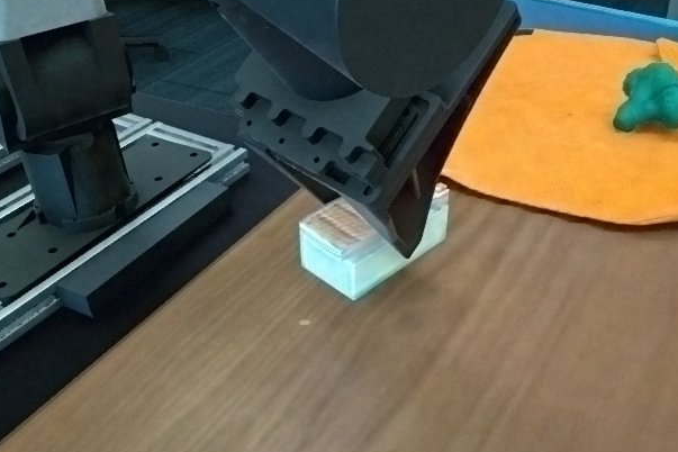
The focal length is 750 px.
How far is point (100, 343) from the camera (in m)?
0.45
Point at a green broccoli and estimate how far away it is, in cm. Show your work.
Pixel: (648, 97)
Edge pixels: (649, 64), (653, 121)
Size in the image = √((653 - 649)² + (121 - 64)²) = 57 px
Real size ≈ 3.8 cm
Distance = focal length × real size / size in the image = 750 × 3.8 / 57 = 50.0 cm
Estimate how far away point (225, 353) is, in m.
0.36
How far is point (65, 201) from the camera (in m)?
0.49
